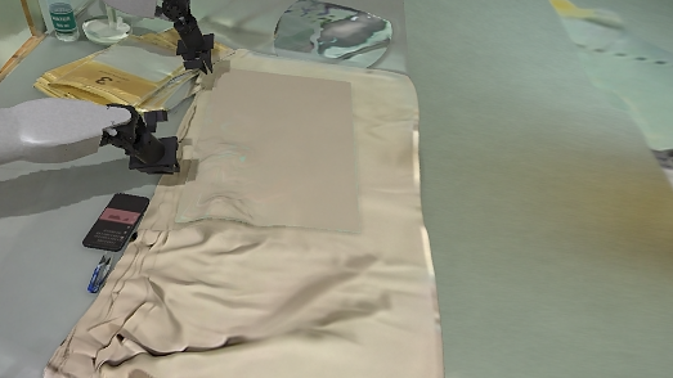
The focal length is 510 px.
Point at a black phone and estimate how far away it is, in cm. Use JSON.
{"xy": [116, 217], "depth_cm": 113.8}
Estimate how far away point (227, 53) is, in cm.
167.6
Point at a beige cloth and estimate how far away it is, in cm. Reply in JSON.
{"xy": [279, 170], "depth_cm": 131.1}
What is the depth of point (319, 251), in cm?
115.4
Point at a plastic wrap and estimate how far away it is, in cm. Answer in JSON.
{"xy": [308, 36], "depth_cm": 188.7}
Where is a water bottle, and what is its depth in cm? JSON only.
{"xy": [59, 7], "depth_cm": 151.4}
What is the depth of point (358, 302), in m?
1.080
